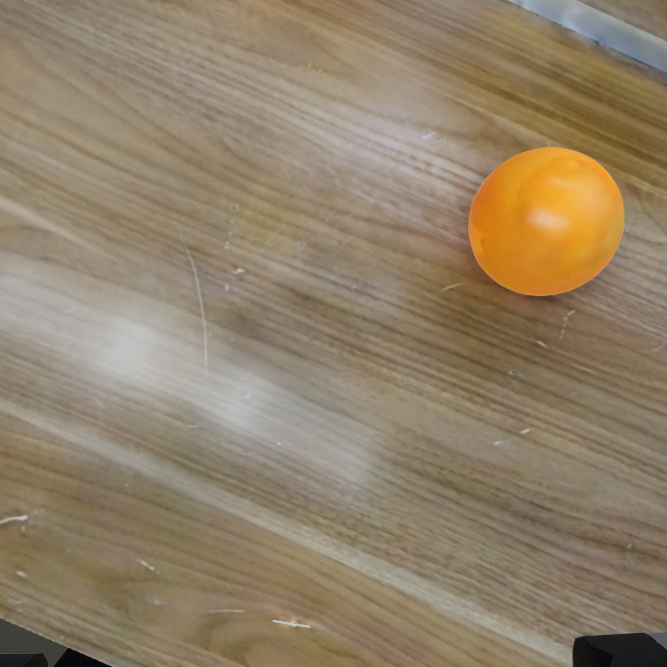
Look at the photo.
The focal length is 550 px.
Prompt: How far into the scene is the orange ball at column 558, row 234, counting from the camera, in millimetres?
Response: I'd estimate 258 mm.

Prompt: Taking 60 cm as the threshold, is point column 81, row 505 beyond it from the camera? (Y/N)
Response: N

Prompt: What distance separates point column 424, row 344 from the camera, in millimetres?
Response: Close to 329 mm.

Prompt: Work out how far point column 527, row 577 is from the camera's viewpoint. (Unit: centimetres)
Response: I'd estimate 32.9 cm.

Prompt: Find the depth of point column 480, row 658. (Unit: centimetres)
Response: It's 32.7 cm away.

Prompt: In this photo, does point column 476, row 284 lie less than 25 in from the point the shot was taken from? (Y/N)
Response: Y

